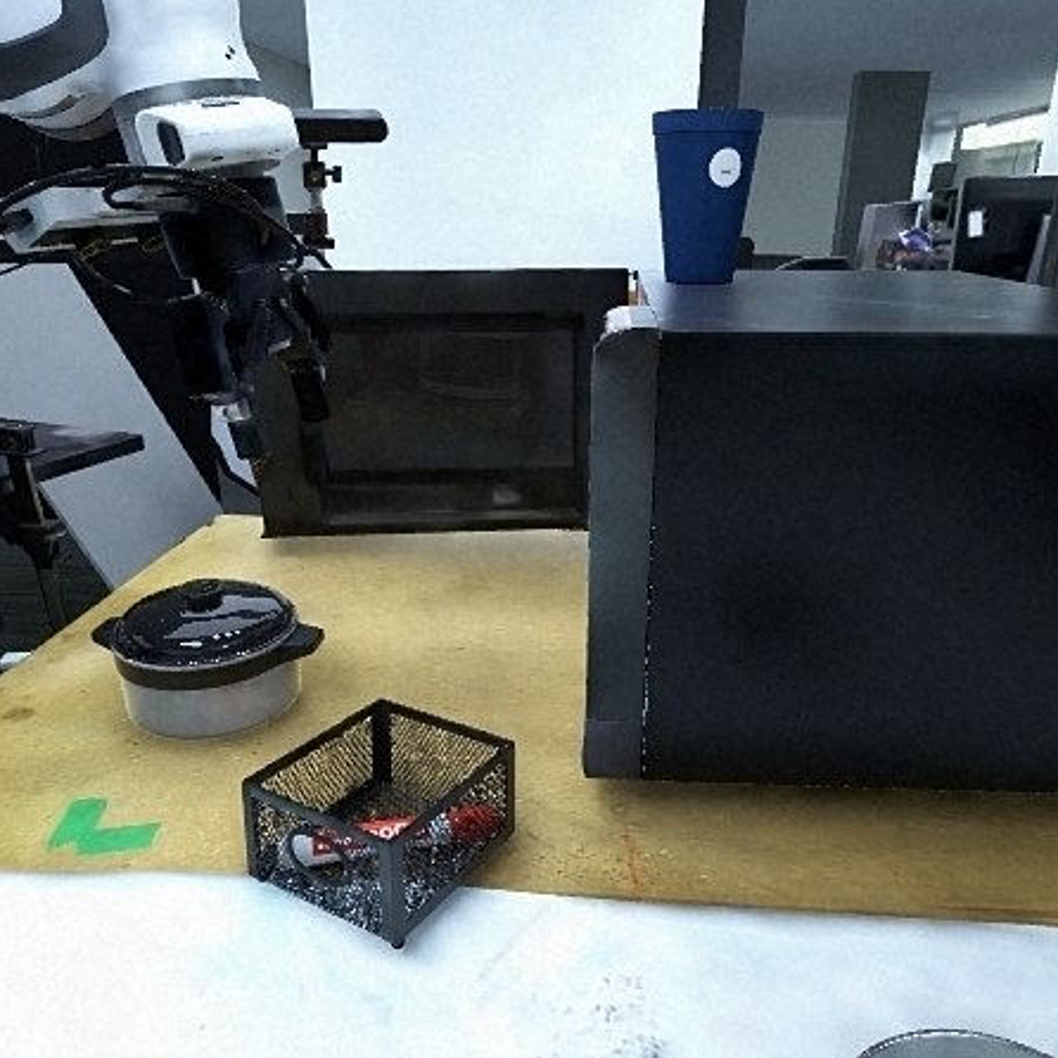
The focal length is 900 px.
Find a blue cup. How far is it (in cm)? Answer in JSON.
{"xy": [689, 148], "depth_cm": 66.0}
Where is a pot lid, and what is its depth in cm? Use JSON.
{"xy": [171, 634], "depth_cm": 59.4}
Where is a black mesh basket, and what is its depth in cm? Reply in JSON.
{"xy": [383, 753], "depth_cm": 56.2}
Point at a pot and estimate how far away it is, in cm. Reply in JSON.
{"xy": [273, 674], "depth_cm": 62.2}
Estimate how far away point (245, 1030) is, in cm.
39.8
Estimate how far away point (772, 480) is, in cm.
46.4
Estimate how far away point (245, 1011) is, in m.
0.41
